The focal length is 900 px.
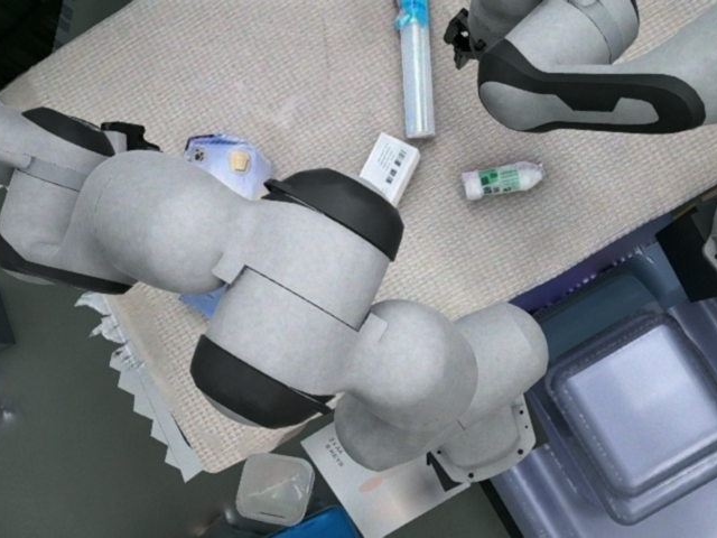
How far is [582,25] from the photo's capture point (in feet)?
2.833

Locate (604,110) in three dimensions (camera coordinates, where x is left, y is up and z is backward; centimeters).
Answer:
(-21.7, 14.0, -79.2)

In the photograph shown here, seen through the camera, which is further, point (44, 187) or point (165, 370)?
point (165, 370)

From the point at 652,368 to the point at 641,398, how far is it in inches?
1.80

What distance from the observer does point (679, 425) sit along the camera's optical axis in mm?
1257

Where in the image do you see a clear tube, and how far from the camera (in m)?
(413,30), 1.350 m

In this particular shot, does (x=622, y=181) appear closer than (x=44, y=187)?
No

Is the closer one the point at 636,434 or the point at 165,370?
the point at 636,434

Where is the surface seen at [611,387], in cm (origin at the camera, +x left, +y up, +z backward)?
(-35.9, -16.8, -127.5)

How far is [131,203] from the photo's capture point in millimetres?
709

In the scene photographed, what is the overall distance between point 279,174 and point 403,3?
0.320 m

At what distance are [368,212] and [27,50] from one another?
64.18 inches

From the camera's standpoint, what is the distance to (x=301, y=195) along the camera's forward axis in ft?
2.298

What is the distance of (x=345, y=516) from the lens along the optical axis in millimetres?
2023

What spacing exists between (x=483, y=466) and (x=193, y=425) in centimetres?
44.5

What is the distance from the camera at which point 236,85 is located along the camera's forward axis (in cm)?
142.8

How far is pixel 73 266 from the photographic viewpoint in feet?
2.696

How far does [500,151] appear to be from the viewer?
1.358 metres
